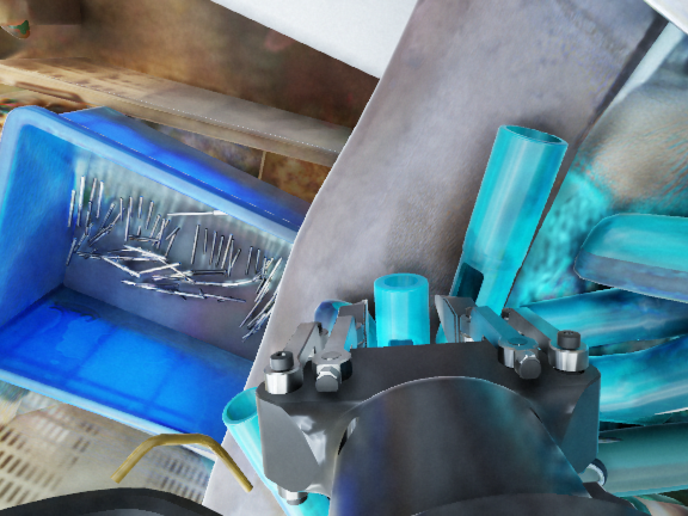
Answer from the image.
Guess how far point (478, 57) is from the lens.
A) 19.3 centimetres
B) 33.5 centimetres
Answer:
A
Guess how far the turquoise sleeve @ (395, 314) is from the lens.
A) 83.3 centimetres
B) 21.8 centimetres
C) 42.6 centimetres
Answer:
B
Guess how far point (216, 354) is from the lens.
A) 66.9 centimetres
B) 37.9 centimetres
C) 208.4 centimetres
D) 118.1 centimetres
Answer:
A
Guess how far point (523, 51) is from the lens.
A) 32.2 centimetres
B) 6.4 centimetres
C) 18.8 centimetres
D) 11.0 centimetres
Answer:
C
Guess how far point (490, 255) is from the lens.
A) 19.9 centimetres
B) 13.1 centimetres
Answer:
A
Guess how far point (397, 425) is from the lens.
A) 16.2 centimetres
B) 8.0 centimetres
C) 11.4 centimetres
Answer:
B
